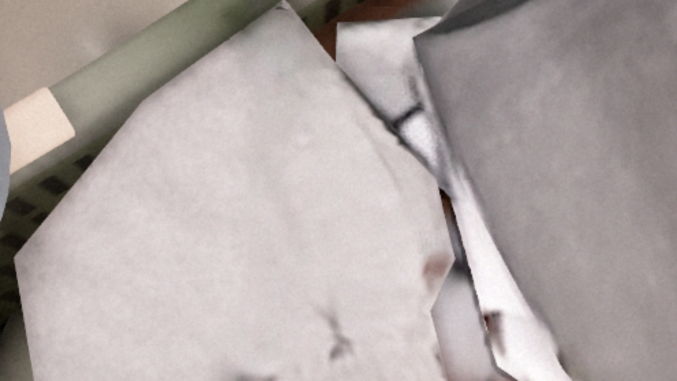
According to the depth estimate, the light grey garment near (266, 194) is 112.5 centimeters from the camera.
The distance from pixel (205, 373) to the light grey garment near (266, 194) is 6.7 centimeters.
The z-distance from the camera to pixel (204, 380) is 110.7 centimeters.
